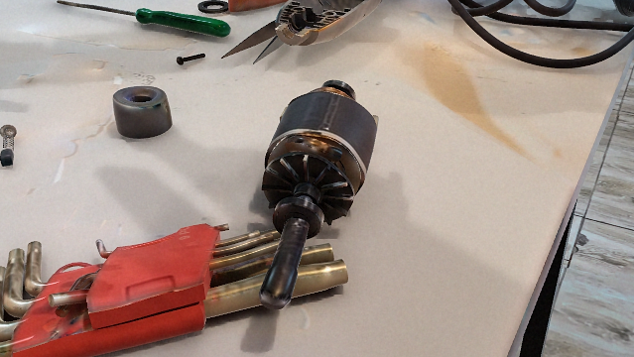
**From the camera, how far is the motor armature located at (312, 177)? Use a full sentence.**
Looking through the camera, the motor armature located at (312, 177) is about 10 inches away.

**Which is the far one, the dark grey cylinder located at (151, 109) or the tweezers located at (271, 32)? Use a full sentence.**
Comparing how far the dark grey cylinder located at (151, 109) and the tweezers located at (271, 32) are from the camera, the farther is the tweezers.

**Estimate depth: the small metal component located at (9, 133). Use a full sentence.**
The estimated depth of the small metal component located at (9, 133) from the camera is 13 inches.

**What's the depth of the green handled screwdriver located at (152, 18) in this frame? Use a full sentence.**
From the viewpoint of this photo, the green handled screwdriver located at (152, 18) is 18 inches away.

